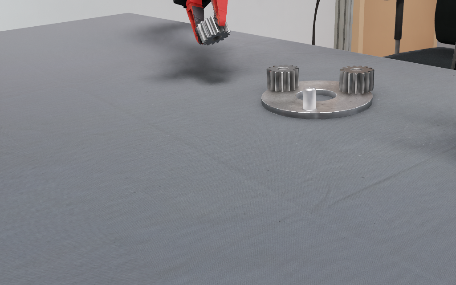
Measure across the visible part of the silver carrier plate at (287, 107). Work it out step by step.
Real size: about 13.4 cm
Edge pixels: (261, 99), (372, 99)
Size in the image = 372 - 261 = 111 px
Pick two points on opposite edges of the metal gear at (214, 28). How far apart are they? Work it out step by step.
Real size: about 4.2 cm
Edge pixels: (199, 35), (227, 24)
Size in the image = sqrt((227 - 199)^2 + (35 - 24)^2) = 30 px
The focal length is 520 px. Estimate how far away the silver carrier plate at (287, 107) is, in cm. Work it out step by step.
Depth = focal length * real size / size in the image = 520 * 13.4 / 111 = 62.8 cm
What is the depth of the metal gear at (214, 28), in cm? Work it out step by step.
Depth = focal length * real size / size in the image = 520 * 4.2 / 30 = 72.8 cm
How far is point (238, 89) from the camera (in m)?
0.721
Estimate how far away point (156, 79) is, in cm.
80.3
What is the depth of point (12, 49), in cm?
110.8
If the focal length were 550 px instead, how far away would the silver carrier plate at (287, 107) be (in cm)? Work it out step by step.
Depth = focal length * real size / size in the image = 550 * 13.4 / 111 = 66.4 cm
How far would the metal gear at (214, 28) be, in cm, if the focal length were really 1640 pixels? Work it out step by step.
Depth = focal length * real size / size in the image = 1640 * 4.2 / 30 = 229.6 cm
